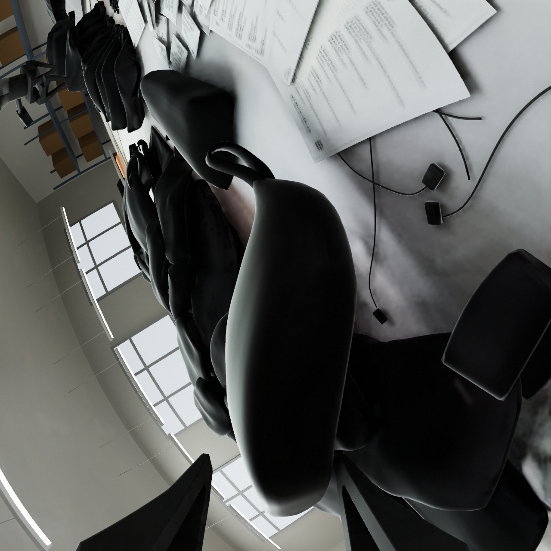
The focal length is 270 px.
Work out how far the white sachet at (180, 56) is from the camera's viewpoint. Depth: 18.6cm.
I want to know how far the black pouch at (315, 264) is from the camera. That's 8.7cm.
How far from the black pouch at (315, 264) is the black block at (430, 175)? The distance is about 5.9cm.
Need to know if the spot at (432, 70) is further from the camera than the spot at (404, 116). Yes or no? no
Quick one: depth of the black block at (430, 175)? It's 8.8cm away.
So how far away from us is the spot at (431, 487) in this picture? Maybe 6.7cm.
